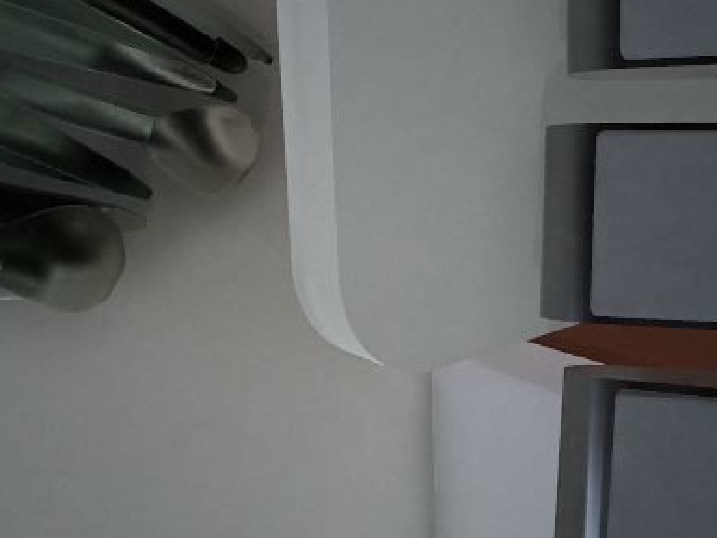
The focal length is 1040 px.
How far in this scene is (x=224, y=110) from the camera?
0.754 ft

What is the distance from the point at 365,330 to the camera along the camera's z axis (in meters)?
0.15

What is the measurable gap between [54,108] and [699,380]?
0.13m

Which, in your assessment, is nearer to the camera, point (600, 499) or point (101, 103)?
point (600, 499)

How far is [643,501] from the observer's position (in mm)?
142

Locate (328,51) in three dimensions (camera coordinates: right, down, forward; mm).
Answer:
(-4, -28, 136)

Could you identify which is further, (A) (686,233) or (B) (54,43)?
(B) (54,43)

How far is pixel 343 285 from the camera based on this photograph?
0.14 metres

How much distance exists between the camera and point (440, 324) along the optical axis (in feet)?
0.52

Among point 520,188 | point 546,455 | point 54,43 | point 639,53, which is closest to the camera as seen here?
point 639,53

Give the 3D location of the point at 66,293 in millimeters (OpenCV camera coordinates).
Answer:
(-59, 5, 212)

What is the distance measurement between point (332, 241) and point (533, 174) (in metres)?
0.04

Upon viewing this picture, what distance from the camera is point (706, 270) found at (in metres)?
0.14

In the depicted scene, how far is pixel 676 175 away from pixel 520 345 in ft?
0.46

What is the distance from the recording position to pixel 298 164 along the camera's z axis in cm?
14.7

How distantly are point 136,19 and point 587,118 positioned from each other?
103mm

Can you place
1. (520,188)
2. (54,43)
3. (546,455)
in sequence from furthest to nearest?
(546,455), (54,43), (520,188)

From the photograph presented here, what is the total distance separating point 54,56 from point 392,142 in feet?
0.30

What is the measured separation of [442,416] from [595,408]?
0.517ft

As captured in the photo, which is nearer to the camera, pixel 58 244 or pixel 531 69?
pixel 531 69

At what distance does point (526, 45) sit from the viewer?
6.25 inches

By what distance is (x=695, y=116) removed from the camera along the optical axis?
18.9cm

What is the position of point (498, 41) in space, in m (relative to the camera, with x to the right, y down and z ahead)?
(0.021, -0.034, 0.155)
